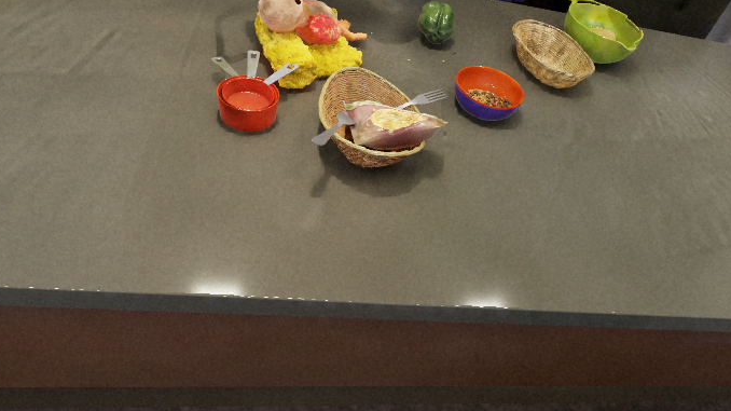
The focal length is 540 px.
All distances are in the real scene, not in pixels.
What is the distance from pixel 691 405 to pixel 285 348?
135.2 centimetres

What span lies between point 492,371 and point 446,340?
258 mm

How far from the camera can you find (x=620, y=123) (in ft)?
3.613

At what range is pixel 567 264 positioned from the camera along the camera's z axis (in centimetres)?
80.1

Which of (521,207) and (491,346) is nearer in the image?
(521,207)

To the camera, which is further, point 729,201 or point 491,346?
point 491,346

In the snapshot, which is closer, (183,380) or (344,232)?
(344,232)

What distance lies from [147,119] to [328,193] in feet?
0.988

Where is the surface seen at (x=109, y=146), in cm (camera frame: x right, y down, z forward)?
(-36.0, -8.5, 82.4)

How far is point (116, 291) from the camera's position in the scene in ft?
2.192

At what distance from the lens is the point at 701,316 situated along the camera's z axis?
0.771 m

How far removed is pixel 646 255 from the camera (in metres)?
0.842

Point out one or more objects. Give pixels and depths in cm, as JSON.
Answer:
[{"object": "pink plush toy", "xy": [320, 28], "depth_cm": 99.2}, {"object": "snack packet", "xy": [411, 126], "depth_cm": 82.3}, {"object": "wicker basket", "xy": [327, 86], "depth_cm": 90.3}]

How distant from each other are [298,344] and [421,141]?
2.468 feet

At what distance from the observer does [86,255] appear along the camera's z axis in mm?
695

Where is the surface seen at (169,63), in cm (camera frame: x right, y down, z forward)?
(-33.1, -24.4, 98.0)

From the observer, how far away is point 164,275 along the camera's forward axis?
690 millimetres

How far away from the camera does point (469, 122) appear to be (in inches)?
39.79
